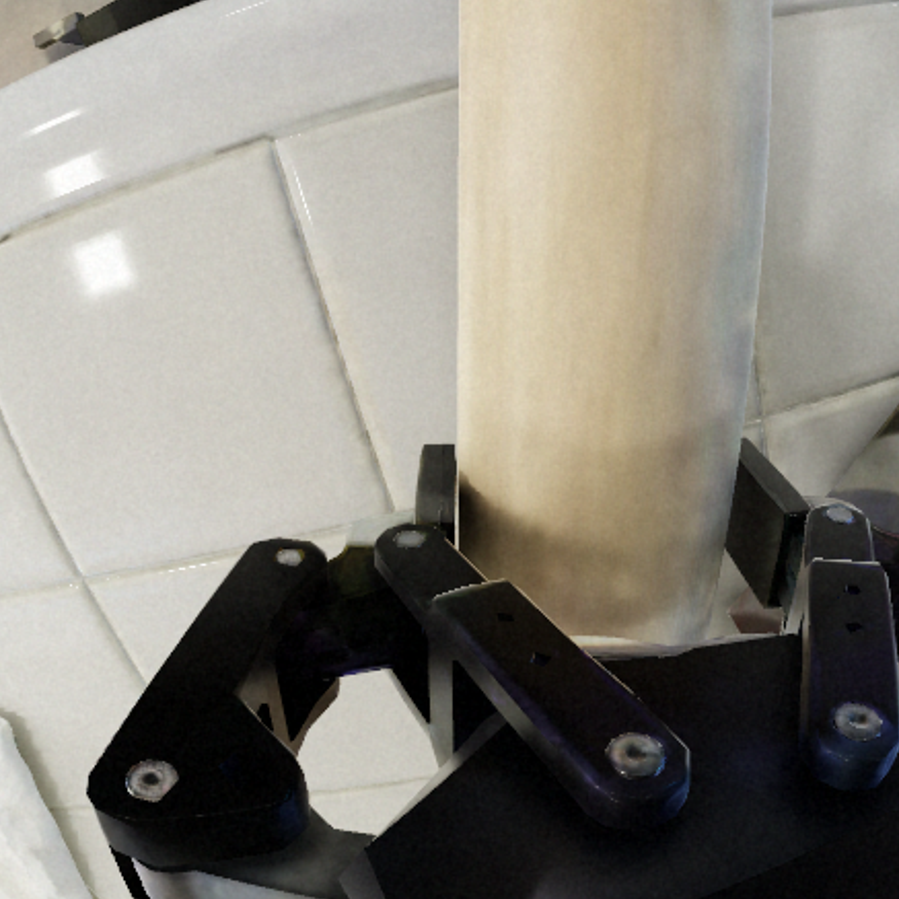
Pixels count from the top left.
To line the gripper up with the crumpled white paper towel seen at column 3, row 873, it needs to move 25.4 centimetres to the left.
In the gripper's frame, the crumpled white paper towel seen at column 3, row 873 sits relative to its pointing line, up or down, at 24.7 centimetres down.
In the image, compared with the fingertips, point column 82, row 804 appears lower.
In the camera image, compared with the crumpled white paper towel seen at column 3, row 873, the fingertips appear higher.
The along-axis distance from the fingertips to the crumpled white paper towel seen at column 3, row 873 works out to 3.5 centimetres.
